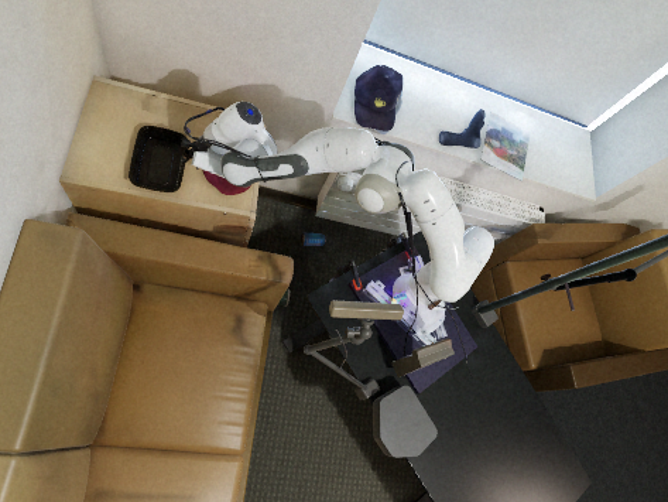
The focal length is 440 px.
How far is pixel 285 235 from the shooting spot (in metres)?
2.366

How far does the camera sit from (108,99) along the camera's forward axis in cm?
157.0

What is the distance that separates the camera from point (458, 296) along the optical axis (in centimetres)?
115.4

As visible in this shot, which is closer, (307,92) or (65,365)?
(65,365)

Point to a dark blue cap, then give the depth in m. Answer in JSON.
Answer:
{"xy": [376, 101], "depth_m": 1.728}

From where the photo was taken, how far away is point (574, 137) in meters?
2.122

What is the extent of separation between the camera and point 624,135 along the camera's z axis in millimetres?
1949

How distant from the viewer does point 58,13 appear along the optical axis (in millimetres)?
1271

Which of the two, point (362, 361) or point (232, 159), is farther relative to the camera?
point (362, 361)

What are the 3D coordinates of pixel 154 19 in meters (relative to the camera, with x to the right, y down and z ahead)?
(-0.535, -0.695, 1.492)

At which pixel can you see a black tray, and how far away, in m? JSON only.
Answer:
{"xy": [163, 143], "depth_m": 1.566}

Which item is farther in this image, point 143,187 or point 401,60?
point 401,60

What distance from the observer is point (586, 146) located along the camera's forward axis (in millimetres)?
2129

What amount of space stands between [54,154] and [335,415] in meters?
1.526

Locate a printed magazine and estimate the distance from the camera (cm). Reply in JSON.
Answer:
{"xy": [499, 154], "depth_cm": 193.1}

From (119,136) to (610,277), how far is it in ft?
5.478

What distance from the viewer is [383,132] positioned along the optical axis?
5.818ft

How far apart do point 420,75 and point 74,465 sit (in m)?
1.906

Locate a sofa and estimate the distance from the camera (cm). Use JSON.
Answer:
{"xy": [115, 447], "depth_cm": 149.5}

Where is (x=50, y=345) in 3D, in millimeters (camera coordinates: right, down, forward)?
(-700, 244, 1154)

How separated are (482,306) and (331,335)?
1.972 ft
